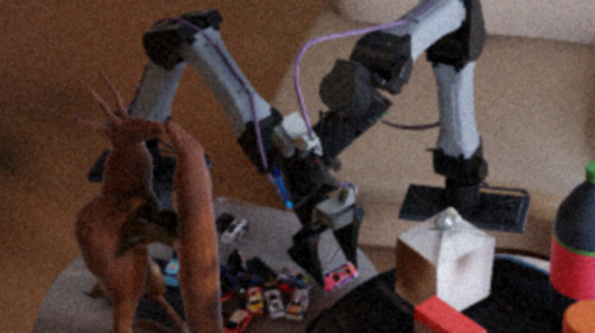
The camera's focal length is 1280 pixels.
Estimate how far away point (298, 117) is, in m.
1.807
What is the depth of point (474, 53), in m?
2.054
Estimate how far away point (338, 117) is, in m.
1.850
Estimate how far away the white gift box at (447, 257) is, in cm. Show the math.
Physical size ≈ 13.7 cm
Edge pixels: (395, 252), (492, 262)
Size in the image = sqrt((492 - 395)^2 + (262 - 252)^2) = 98 px
Distance = focal length * physical size / size in the image = 1280 * 13.7 / 98 = 178.9 cm
